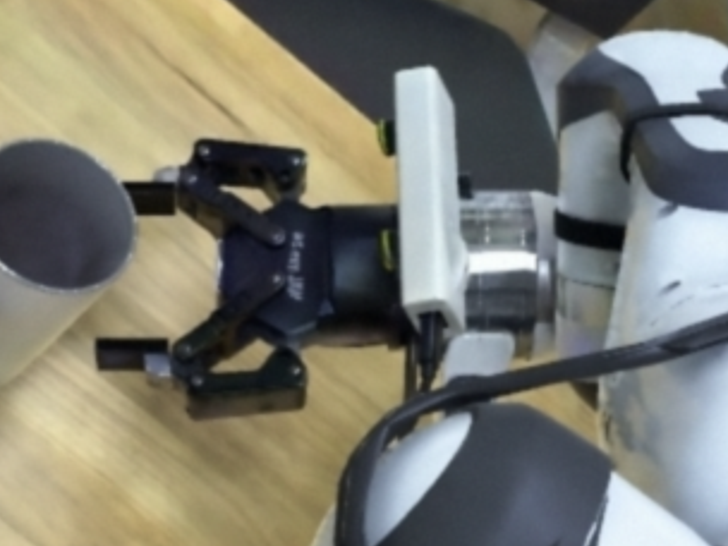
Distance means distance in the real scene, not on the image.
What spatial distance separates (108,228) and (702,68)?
1.003 ft

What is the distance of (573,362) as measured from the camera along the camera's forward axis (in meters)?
0.587

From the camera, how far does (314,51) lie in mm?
1576

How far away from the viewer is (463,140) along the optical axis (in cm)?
161.0

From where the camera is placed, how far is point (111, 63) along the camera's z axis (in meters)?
1.175

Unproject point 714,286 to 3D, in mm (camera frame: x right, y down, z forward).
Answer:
(120, 5, 671)

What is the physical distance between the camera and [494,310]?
3.208 ft

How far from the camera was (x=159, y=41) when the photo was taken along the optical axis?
1.200 meters

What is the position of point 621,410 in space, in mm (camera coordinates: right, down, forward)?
(85, 45, 650)

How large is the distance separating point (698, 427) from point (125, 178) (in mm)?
610

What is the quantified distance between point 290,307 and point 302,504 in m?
0.152

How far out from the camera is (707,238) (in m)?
0.706

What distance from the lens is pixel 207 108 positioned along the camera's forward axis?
3.916ft
